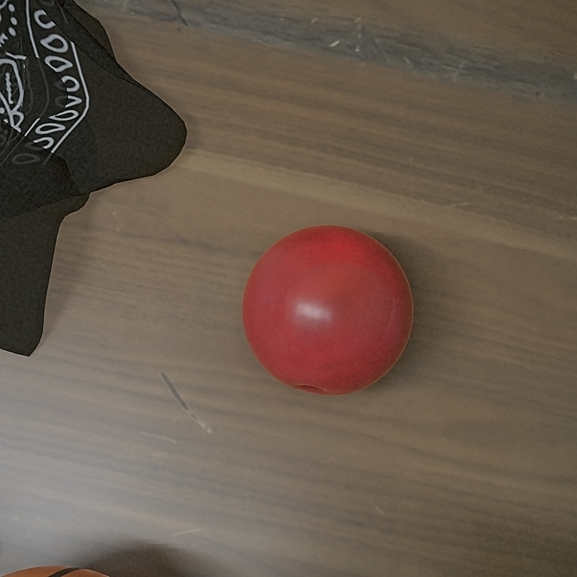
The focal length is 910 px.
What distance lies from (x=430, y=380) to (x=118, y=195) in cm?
18.2

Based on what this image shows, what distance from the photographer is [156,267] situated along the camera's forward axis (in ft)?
1.501

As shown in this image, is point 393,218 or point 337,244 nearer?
point 337,244

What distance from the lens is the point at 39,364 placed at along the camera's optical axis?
1.472ft

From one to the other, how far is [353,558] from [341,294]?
0.460 ft

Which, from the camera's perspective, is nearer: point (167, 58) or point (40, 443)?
point (40, 443)

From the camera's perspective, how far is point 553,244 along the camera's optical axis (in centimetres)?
46.3

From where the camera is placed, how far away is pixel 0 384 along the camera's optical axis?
1.466 feet

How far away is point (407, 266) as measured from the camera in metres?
0.460

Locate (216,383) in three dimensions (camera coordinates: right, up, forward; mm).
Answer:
(-35, -47, 449)

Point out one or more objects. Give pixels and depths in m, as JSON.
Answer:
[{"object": "red ball", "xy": [298, 306], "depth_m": 0.380}]

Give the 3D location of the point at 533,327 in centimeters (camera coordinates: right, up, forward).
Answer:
(12.2, -1.9, 45.6)

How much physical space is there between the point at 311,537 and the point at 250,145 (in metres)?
0.198

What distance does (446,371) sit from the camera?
45.2cm

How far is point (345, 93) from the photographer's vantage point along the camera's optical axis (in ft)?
1.554

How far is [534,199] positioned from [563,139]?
3.6cm

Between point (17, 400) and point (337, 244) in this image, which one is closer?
point (337, 244)

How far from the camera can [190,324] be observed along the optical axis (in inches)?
17.85
